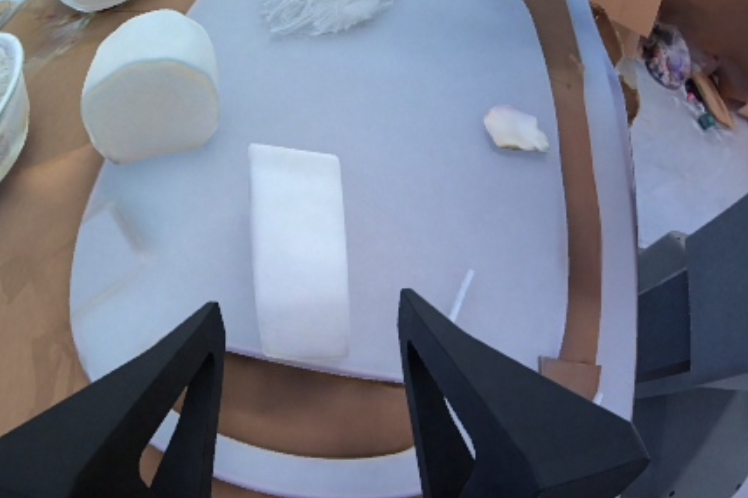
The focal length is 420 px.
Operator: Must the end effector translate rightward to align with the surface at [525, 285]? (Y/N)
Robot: Y
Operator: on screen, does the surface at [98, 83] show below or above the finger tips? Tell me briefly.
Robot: In the camera image, the surface at [98, 83] is above the finger tips.
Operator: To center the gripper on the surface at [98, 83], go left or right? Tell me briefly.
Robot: From what I can see, left.
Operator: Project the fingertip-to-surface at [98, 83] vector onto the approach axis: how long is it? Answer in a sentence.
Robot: I'd say 54 mm.
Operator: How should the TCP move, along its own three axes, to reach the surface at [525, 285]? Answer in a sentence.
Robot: It's 82 mm right, 16 mm down and 26 mm forward in the gripper's frame.
